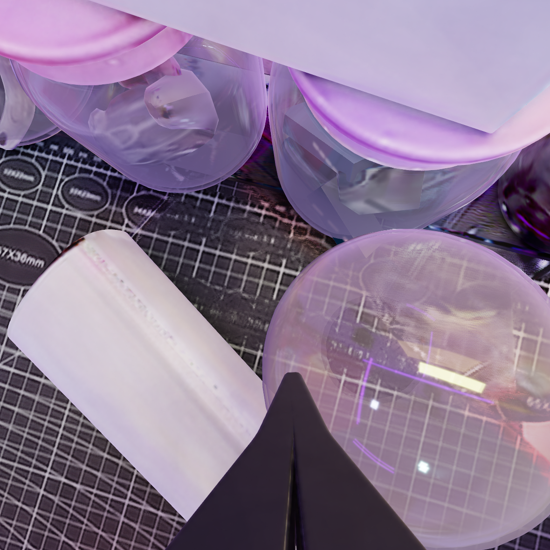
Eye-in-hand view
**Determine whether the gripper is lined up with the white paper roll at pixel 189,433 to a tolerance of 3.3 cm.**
No.

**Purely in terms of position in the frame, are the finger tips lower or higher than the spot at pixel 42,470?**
Higher.

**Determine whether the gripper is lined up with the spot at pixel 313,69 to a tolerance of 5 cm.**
No.

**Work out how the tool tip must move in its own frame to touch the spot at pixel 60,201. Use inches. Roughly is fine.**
6 in left, 1 in up, 5 in forward.

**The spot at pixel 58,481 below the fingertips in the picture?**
Yes.

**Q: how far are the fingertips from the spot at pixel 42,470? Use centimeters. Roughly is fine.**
Approximately 19 cm.

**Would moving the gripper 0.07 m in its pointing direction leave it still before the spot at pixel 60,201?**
Yes.

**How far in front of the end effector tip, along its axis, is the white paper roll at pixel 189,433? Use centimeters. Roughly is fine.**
Approximately 2 cm.

